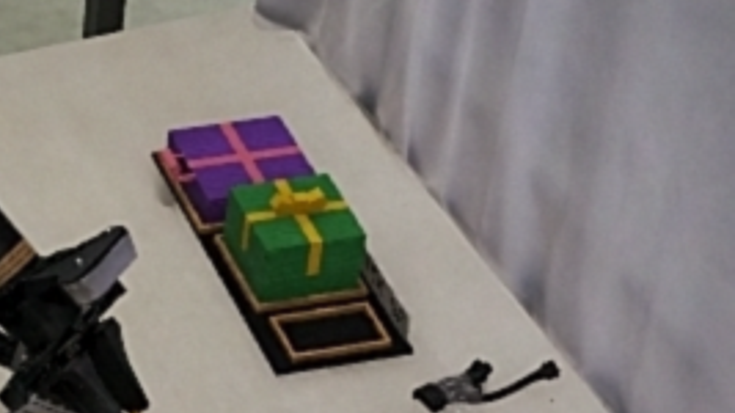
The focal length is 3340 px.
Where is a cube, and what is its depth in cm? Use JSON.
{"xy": [317, 240], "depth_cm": 275.1}
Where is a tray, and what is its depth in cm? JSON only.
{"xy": [331, 334], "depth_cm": 275.7}
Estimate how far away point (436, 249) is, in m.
2.864
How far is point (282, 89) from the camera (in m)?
3.035
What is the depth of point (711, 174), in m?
2.500
